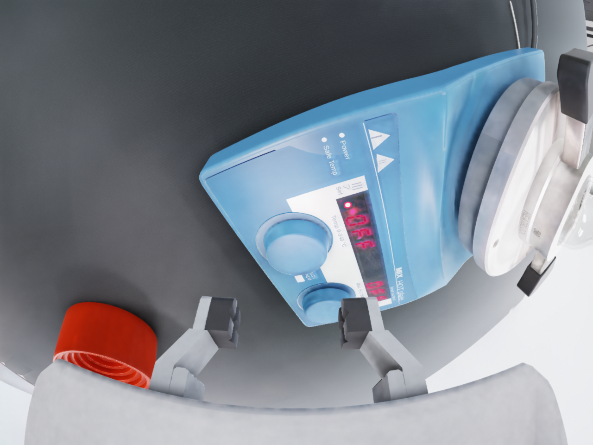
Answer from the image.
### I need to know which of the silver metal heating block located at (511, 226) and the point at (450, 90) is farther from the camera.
silver metal heating block located at (511, 226)

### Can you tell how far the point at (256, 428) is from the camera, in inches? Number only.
2.1

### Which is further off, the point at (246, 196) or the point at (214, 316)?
point at (246, 196)

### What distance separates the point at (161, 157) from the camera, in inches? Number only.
5.2

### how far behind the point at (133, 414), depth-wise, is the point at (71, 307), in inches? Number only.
4.0

